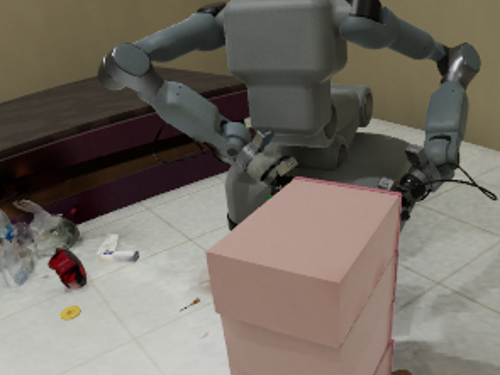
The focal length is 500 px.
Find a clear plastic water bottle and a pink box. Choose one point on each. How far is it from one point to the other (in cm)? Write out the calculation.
Clear plastic water bottle: at (11, 270), depth ≈ 149.0 cm
Pink box: at (268, 282), depth ≈ 67.4 cm
Gap across the image ≈ 96.9 cm
Depth gap = 149.0 - 67.4 = 81.6 cm
Total distance = sqrt(gap across the image^2 + depth gap^2) = sqrt(96.9^2 + 81.6^2) = 126.7 cm
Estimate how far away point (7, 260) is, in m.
1.47
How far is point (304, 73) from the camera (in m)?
1.20
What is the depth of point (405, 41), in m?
1.20
